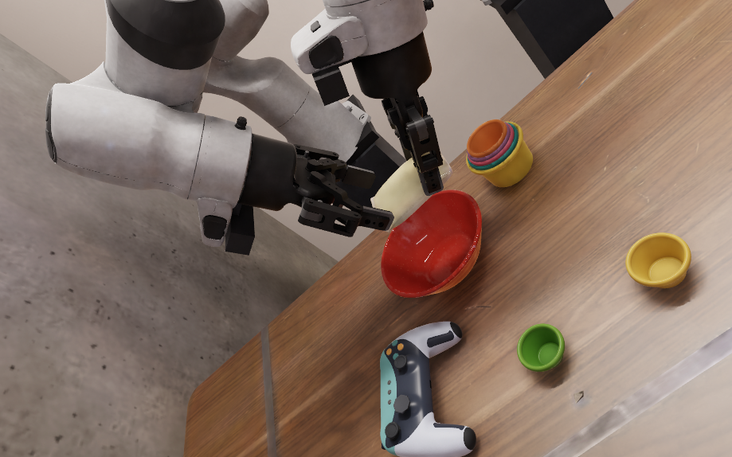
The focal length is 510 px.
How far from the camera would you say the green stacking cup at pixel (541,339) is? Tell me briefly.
It's about 21.0 in away.
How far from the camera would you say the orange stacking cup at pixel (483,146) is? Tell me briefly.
It's about 28.0 in away.
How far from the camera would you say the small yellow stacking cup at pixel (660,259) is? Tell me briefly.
It's about 19.6 in away.
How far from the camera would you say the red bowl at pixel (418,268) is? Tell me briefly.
It's about 28.6 in away.
